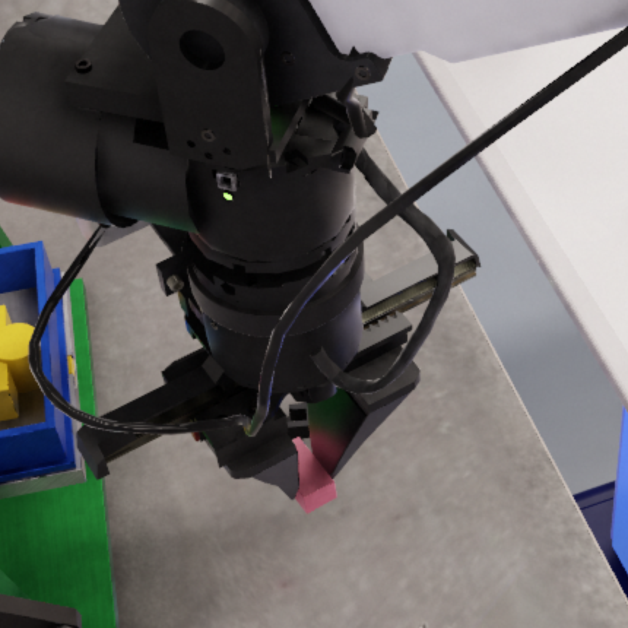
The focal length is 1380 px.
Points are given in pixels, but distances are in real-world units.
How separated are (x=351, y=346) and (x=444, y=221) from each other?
1400mm

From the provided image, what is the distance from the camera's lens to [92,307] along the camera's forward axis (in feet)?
2.551

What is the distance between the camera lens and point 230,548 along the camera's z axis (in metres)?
0.660

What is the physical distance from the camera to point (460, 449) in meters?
0.686

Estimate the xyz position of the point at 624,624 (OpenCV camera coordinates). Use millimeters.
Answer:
(139, 139, 611)

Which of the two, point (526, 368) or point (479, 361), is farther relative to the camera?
point (526, 368)

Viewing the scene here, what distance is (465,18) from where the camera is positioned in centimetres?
34.4

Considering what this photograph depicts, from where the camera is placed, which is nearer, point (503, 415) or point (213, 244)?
point (213, 244)

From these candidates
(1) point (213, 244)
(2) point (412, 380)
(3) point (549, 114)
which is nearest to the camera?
(1) point (213, 244)

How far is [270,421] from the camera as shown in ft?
1.623

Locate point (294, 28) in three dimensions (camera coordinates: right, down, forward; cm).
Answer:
(-0.5, -7.5, 36.6)

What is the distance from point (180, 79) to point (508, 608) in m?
0.339

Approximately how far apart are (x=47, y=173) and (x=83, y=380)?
30.7cm

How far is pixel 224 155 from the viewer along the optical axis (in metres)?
0.393

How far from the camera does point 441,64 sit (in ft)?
2.895

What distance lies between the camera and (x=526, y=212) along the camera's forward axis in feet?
2.581

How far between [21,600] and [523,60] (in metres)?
0.486
